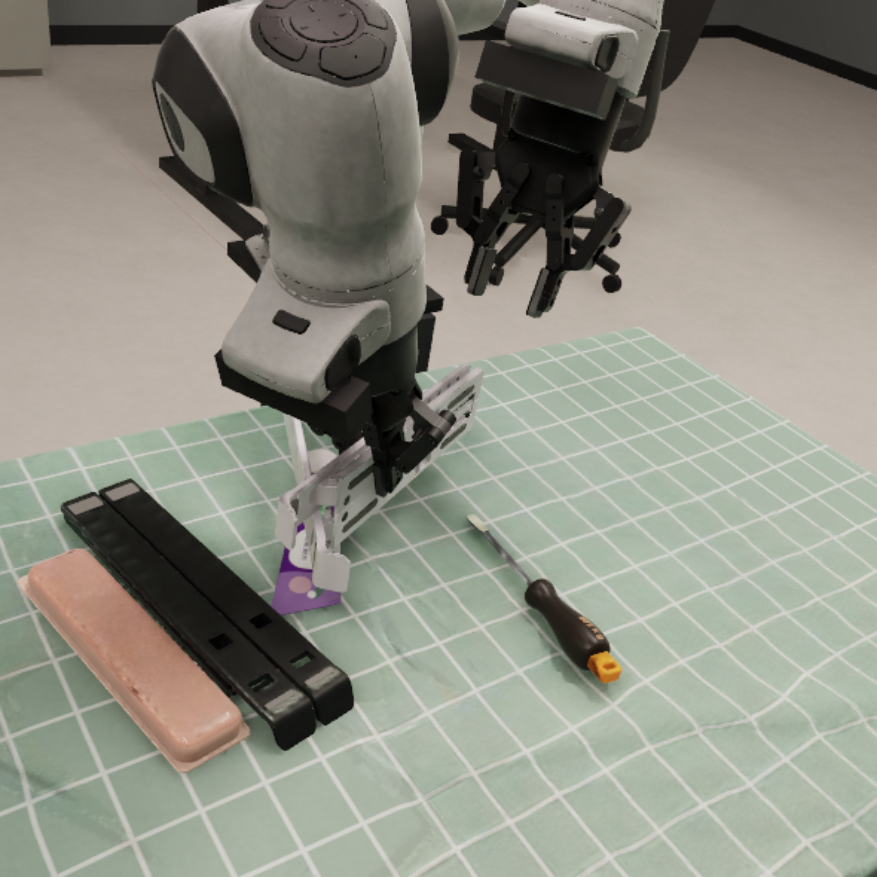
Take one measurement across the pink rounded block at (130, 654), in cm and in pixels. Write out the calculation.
Physical span: about 4.6 cm
Edges: (104, 677), (161, 628)
Apparent span = sqrt((161 - 104)^2 + (677 - 628)^2) = 75 px
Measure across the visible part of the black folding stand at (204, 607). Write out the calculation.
Physical span: about 6.3 cm
Edges: (175, 638), (236, 575)
Apparent span = sqrt((236 - 175)^2 + (638 - 575)^2) = 88 px
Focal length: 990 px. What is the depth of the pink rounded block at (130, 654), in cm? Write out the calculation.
Distance = focal length * physical span / apparent span = 990 * 4.6 / 75 = 60.7 cm
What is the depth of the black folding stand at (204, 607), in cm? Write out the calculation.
Distance = focal length * physical span / apparent span = 990 * 6.3 / 88 = 70.9 cm
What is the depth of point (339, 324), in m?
0.541
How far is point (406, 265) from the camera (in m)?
0.547
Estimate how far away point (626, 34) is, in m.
0.672
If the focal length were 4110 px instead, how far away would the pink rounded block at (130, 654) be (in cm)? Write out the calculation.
Distance = focal length * physical span / apparent span = 4110 * 4.6 / 75 = 252.1 cm
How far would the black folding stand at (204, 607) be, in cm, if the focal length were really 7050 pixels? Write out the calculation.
Distance = focal length * physical span / apparent span = 7050 * 6.3 / 88 = 504.7 cm
